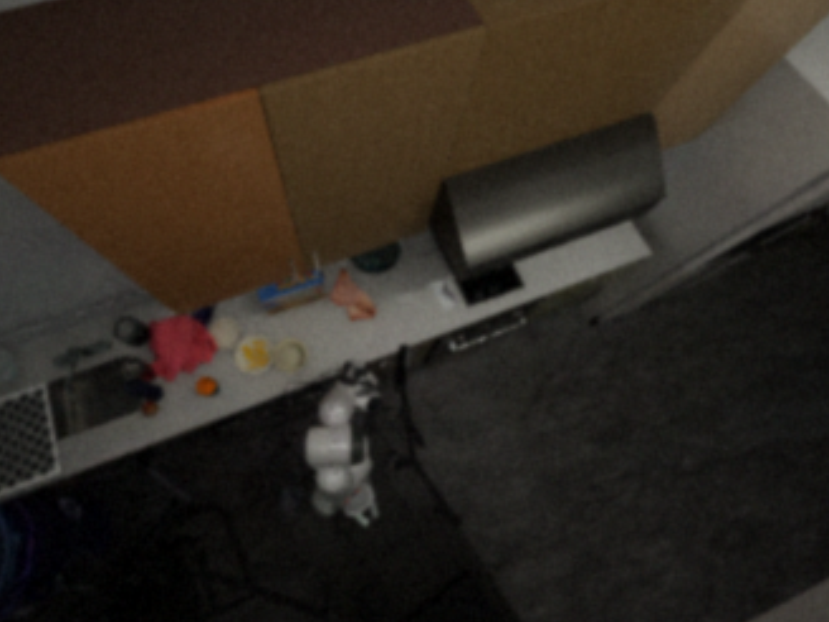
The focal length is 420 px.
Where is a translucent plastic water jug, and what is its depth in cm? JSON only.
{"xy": [3, 367], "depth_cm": 175.7}
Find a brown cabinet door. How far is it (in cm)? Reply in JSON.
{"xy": [342, 180], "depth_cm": 106.9}
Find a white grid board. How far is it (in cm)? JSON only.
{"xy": [16, 431], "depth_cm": 173.8}
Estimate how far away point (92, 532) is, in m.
2.21
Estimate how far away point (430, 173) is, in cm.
119.0
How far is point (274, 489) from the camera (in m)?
1.83
